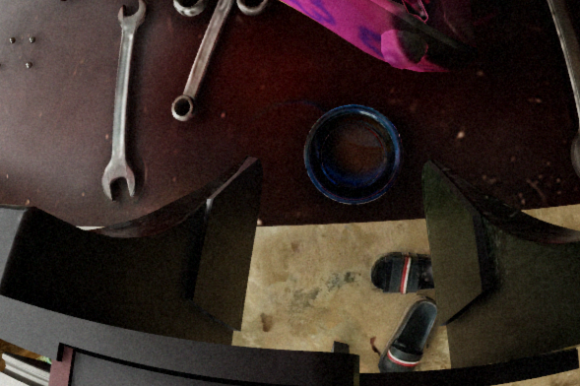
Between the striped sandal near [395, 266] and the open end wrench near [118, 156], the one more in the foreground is the open end wrench.
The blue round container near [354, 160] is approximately 43 millimetres in width.
